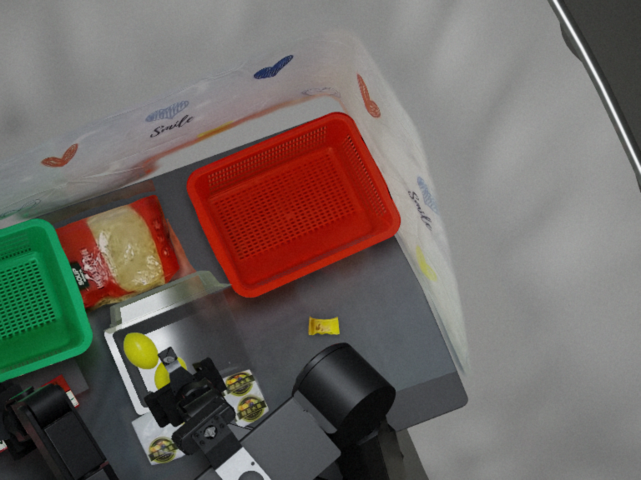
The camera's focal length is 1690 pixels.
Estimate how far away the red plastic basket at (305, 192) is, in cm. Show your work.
True size ≈ 33.9 cm
Edges: (208, 240), (377, 166)
Size in the image = √((377 − 208)² + (240 − 166)²) = 184 px
Depth = focal length × true size ÷ size in the image = 1690 × 33.9 ÷ 184 = 311.4 cm
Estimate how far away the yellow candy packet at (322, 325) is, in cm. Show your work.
True size ≈ 5.6 cm
Edges: (308, 325), (338, 325)
Size in the image = 338 − 308 = 30 px
Depth = focal length × true size ÷ size in the image = 1690 × 5.6 ÷ 30 = 315.5 cm
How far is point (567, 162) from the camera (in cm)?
223.5
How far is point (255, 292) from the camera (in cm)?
301.9
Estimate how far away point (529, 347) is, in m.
2.67
